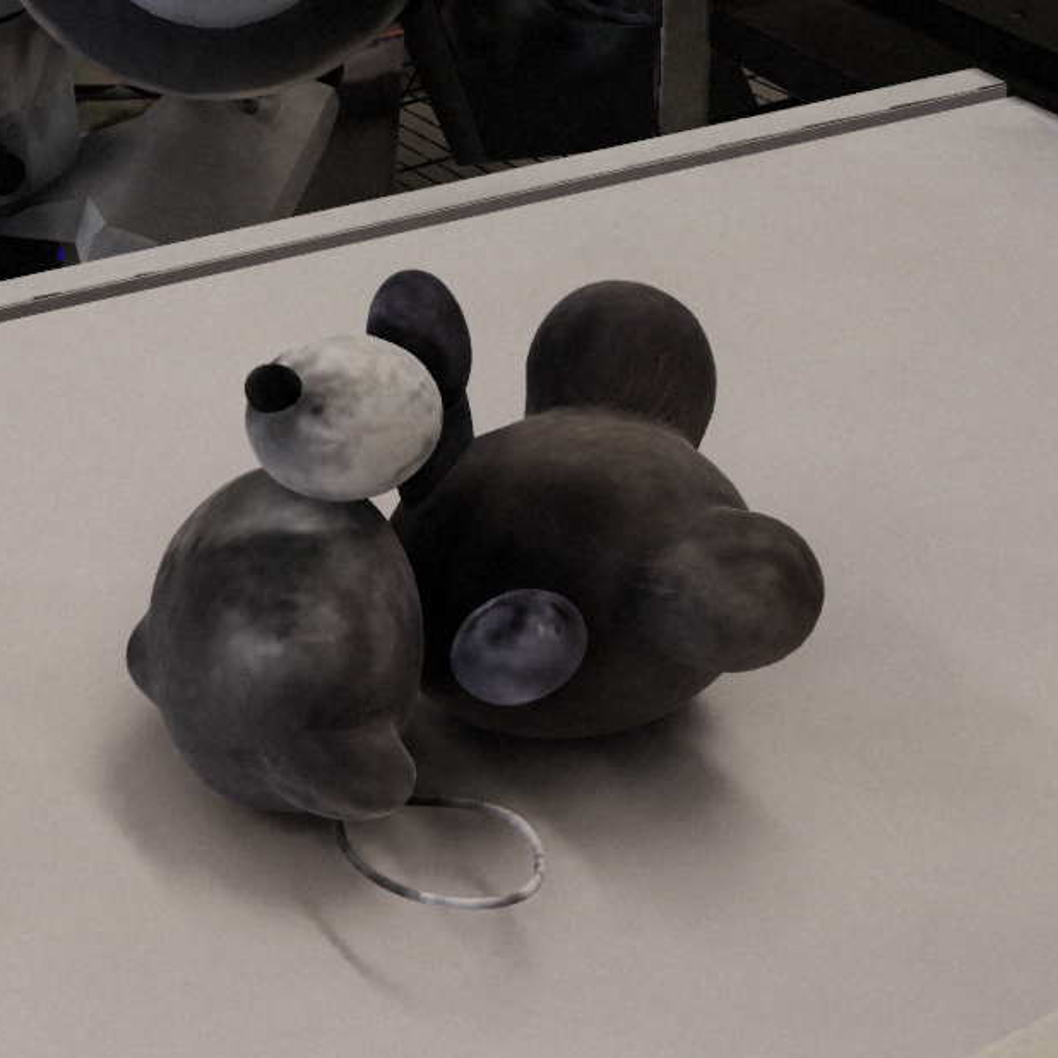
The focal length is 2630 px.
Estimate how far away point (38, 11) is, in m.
0.570
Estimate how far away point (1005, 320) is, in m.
0.343
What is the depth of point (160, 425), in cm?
33.7
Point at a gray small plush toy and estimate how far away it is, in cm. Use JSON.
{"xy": [569, 598], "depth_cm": 24.8}
